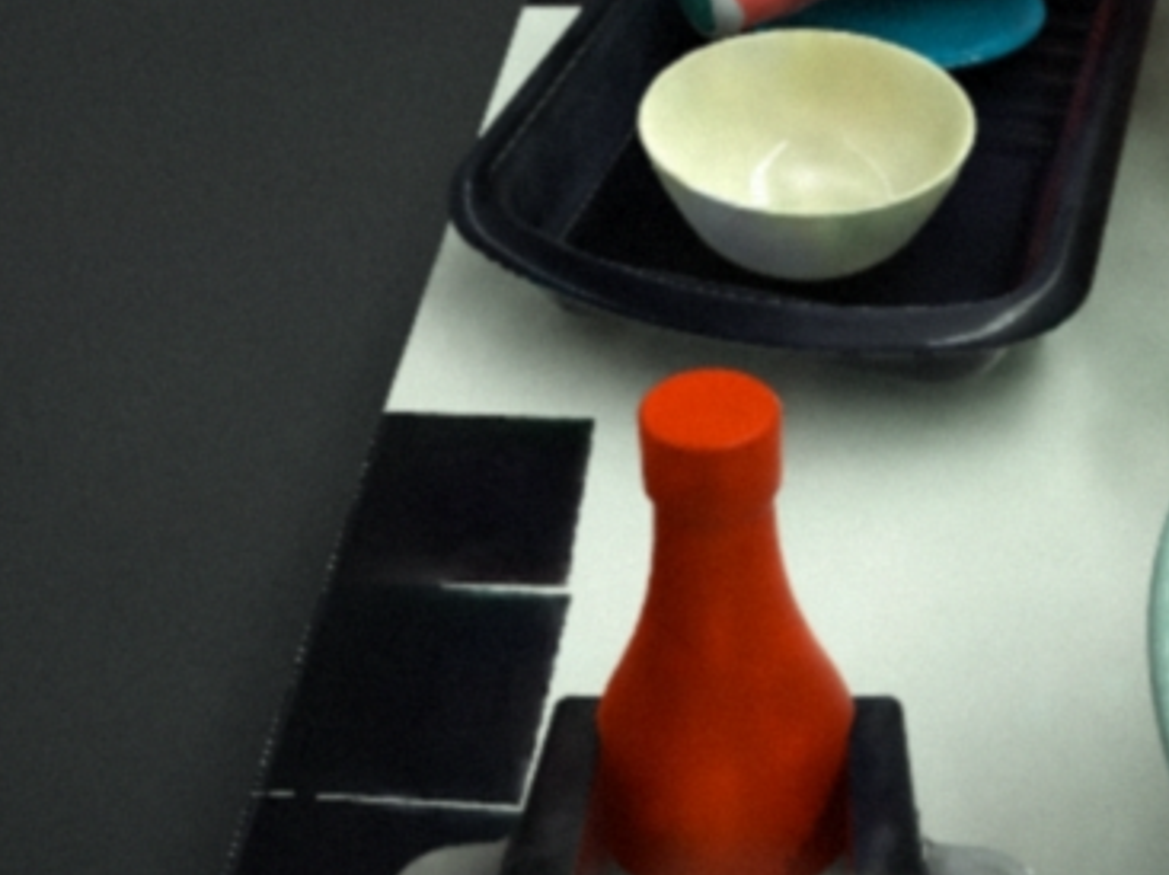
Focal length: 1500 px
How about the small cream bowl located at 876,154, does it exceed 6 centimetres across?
Yes
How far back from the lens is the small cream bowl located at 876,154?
39.7 centimetres
